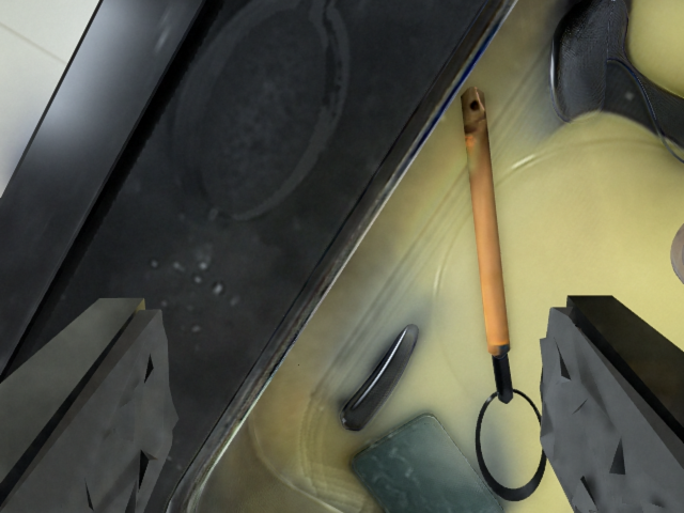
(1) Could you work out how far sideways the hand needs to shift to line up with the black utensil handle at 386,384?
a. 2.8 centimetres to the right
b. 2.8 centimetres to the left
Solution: a
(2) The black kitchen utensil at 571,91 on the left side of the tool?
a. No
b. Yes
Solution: a
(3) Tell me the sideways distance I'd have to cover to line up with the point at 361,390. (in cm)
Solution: 1.1 centimetres to the right
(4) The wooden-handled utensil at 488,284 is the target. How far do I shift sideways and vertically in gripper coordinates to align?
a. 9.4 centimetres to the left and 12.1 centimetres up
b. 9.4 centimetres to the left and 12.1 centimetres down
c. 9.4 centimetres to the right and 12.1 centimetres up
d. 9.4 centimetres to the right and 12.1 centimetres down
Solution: d
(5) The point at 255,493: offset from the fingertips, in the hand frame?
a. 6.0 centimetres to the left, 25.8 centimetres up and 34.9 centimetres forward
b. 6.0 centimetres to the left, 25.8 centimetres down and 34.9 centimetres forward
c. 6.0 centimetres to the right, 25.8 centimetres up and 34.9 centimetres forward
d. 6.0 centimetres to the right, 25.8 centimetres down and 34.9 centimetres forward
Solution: b
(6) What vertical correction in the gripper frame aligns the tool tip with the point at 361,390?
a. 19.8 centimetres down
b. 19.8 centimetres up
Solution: a
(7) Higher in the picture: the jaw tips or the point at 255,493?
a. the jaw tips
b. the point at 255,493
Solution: a
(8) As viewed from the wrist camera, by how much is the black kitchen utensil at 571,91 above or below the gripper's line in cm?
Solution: 0.3 centimetres up
